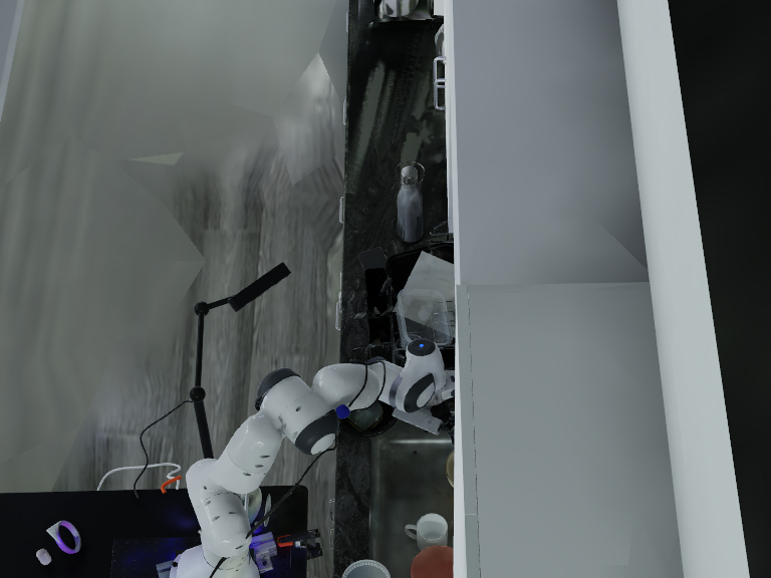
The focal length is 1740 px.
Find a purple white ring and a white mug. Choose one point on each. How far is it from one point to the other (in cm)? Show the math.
Purple white ring: pixel (61, 545), depth ≈ 436.8 cm
White mug: pixel (427, 525), depth ≈ 443.8 cm
Offset in the image plane ≈ 92.2 cm
Depth offset = 443.8 - 436.8 = 7.0 cm
Distance = sqrt(offset in the image plane^2 + depth offset^2) = sqrt(92.2^2 + 7.0^2) = 92.5 cm
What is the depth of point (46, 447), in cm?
552.9
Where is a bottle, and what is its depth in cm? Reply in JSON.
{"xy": [409, 216], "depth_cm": 480.7}
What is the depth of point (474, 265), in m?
2.99
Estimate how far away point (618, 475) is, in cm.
271.5
